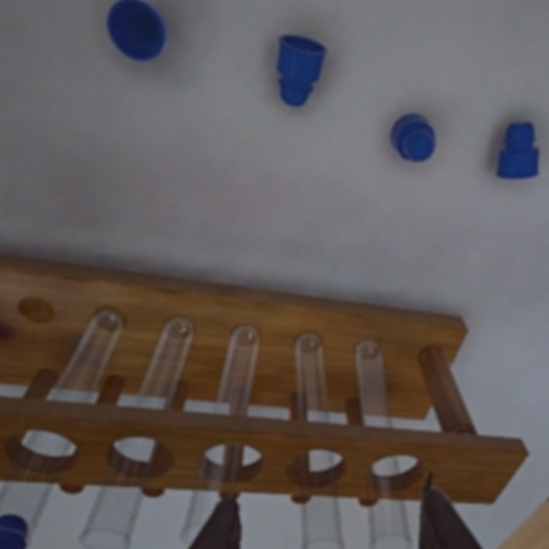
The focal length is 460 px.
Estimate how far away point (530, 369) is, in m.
0.265
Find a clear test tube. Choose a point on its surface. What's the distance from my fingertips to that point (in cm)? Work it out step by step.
Where the fingertips would meet: pixel (331, 511), depth ≈ 9.9 cm
Clear test tube: pixel (124, 500), depth ≈ 13.8 cm
Forward = object depth - fingertip depth = 13.8 - 9.9 = 3.9 cm
Right of the fingertips ≈ -6.3 cm
Down from the fingertips ≈ 1.5 cm
Total distance = sqrt(forward^2 + right^2 + down^2) = sqrt(3.9^2 + (-6.3)^2 + 1.5^2) = 7.6 cm
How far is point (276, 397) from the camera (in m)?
0.242
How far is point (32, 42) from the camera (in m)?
0.154
